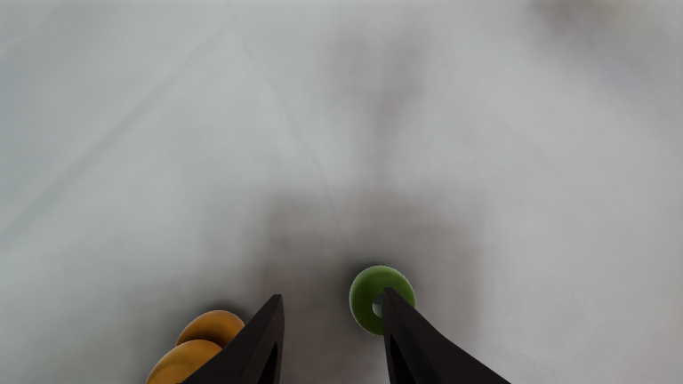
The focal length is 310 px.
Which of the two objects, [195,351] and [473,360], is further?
[195,351]

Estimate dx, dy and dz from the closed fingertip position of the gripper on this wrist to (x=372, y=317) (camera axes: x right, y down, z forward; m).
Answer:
(0.016, 0.013, 0.022)

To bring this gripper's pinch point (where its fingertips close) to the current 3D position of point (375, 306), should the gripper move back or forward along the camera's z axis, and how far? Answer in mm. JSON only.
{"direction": "forward", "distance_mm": 37}

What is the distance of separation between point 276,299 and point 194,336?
5.4 cm

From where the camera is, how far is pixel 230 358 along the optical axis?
6.8 centimetres

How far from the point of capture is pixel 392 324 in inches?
3.54

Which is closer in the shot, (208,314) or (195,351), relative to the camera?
(195,351)

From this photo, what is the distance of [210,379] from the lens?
0.06 m

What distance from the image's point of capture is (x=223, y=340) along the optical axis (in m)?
0.13

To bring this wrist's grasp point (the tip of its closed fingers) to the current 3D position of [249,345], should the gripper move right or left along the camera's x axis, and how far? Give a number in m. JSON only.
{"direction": "left", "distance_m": 0.018}

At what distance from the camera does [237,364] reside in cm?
6.5

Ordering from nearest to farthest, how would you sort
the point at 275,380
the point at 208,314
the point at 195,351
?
the point at 275,380, the point at 195,351, the point at 208,314

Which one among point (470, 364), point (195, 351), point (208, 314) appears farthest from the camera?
point (208, 314)

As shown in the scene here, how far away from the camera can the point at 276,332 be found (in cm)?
9.3

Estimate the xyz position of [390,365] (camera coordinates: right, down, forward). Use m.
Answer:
(0.015, 0.052, 0.094)

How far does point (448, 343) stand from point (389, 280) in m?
0.06

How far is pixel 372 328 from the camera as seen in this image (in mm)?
130

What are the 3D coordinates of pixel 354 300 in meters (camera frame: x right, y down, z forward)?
(0.005, 0.045, 0.132)

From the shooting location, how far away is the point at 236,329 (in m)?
0.13

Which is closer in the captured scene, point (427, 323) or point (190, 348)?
point (427, 323)

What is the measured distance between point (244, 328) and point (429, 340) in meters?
0.05

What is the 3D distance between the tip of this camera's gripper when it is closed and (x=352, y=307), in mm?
27

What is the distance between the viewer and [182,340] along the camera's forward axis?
128 mm

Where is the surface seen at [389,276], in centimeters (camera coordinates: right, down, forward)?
(2.0, 3.5, 13.2)

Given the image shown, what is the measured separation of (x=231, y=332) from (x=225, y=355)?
0.07 meters
